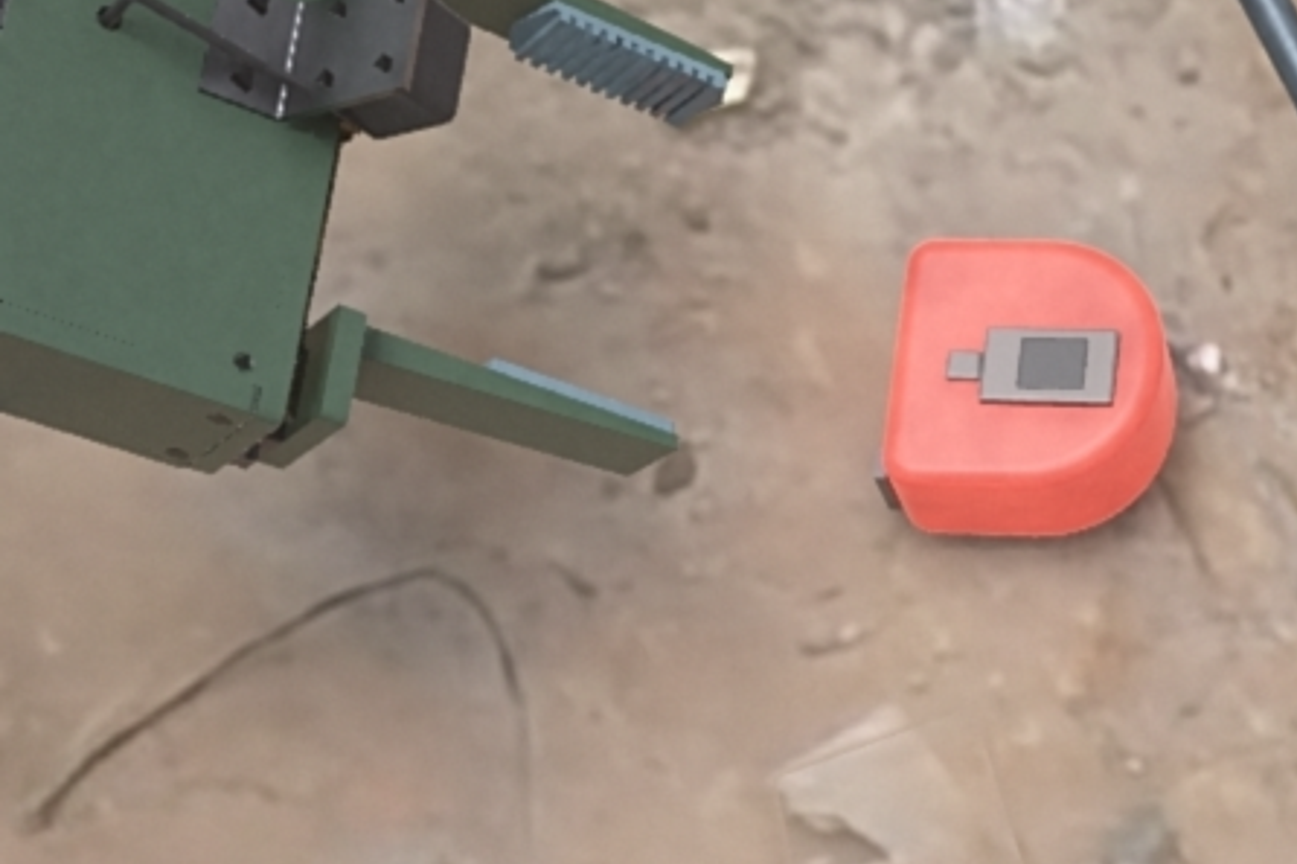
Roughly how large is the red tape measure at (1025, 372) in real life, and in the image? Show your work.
Actual size ≈ 7.2 cm
Edges: (1021, 534), (1029, 241)
Size in pixels = √((1029 - 1021)² + (534 - 241)²) = 293 px
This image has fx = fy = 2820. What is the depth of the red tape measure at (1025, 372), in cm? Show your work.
Depth = focal length × actual size / size in pixels = 2820 × 7.2 / 293 = 69.3 cm
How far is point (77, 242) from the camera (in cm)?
55.4
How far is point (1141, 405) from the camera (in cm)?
67.3
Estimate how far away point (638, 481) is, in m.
0.731
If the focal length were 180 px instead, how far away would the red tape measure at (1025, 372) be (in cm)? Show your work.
Depth = focal length × actual size / size in pixels = 180 × 7.2 / 293 = 4.4 cm
